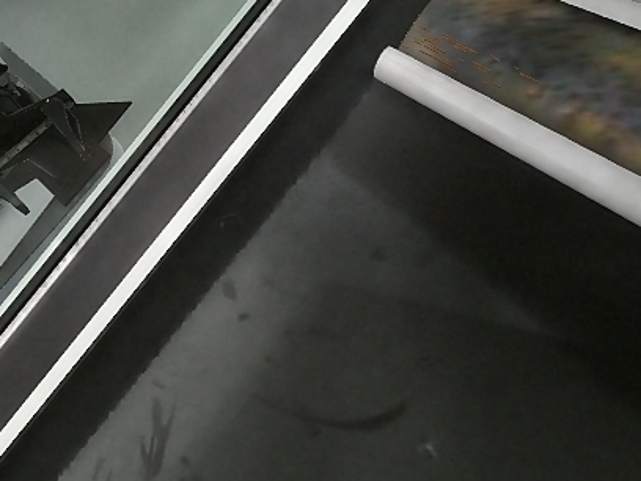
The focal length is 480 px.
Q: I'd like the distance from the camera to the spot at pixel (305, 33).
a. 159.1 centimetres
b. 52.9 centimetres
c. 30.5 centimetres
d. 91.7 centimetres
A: b
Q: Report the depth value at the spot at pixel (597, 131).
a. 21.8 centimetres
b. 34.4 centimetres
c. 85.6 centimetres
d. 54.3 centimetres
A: d
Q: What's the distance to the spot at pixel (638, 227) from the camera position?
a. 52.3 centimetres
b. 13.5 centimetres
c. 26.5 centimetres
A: a
